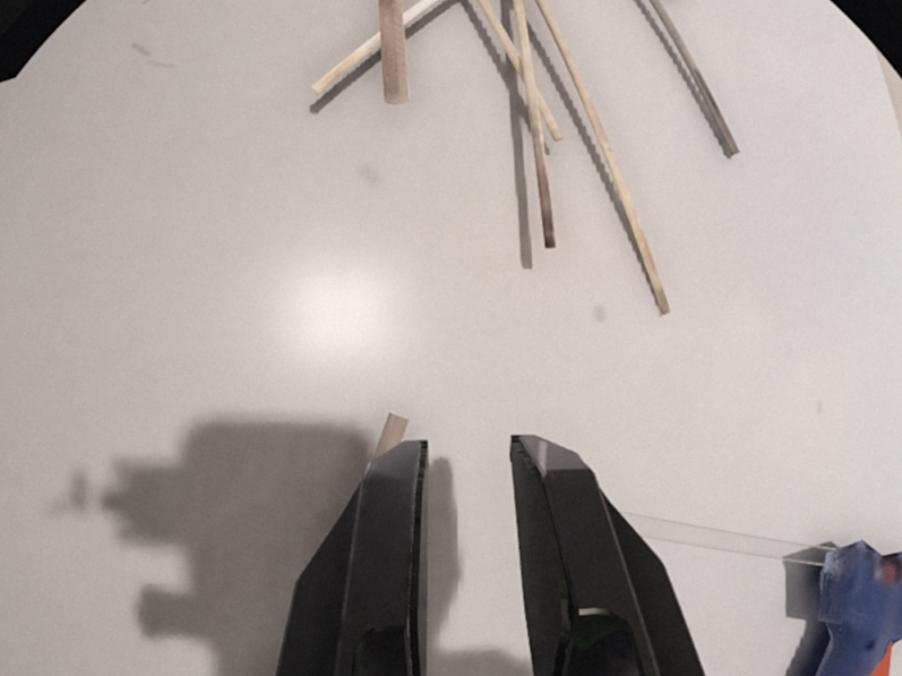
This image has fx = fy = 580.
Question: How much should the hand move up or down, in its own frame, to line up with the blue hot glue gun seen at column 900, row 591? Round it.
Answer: 9 centimetres down

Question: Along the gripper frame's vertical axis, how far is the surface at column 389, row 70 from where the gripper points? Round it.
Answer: 7 centimetres up

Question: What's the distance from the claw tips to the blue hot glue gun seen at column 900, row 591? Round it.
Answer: 20 centimetres

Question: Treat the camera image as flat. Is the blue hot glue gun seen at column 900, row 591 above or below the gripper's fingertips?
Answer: below

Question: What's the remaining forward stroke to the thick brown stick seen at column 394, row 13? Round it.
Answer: 8 centimetres

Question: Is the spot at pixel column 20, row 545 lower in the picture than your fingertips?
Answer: yes

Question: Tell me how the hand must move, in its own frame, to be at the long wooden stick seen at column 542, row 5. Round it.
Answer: 3 centimetres to the right, 10 centimetres up, 11 centimetres forward

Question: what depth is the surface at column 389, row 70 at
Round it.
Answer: 14 centimetres

